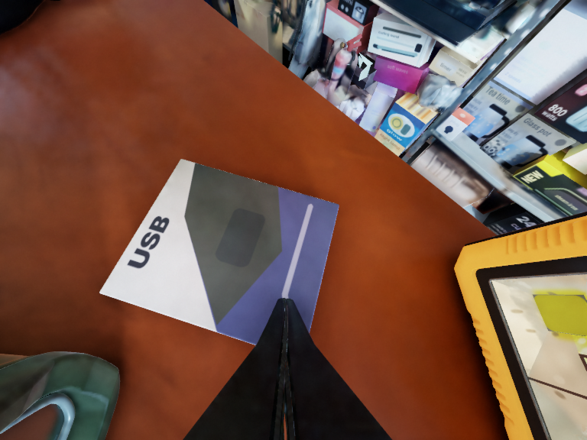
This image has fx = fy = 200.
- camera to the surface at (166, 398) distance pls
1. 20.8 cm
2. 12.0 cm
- 2
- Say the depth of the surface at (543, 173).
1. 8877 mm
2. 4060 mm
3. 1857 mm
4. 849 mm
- 4
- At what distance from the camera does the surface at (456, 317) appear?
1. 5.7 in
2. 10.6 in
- 1
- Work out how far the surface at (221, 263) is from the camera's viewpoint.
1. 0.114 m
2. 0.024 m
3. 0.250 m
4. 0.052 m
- 1
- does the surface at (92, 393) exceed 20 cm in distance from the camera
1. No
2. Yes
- 1
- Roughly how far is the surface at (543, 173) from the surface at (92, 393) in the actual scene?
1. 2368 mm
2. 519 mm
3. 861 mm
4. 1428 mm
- 4
